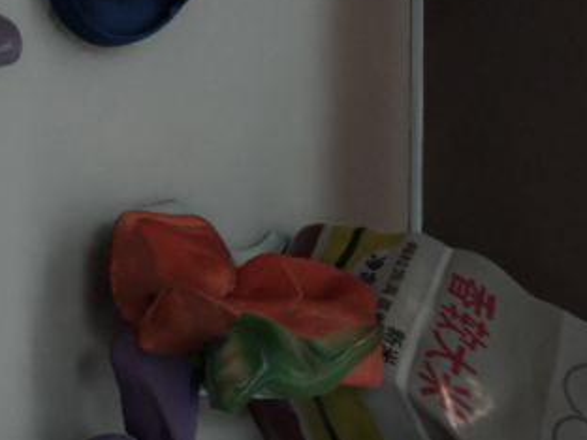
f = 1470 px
**Question:** From this vantage point, how far off is the coral cloth seen at (190, 307)? A rough figure will do.
**Answer:** 91 centimeters

**Question:** Say how far the coral cloth seen at (190, 307) is from pixel (72, 358). A rough figure will do.
**Answer:** 12 centimeters

**Question:** Distance from pixel (215, 51) to pixel (198, 224)? A rough figure will do.
**Answer:** 14 centimeters

**Question:** Less than 200 centimeters from the camera: is that where pixel (330, 247) is?
**Answer:** yep

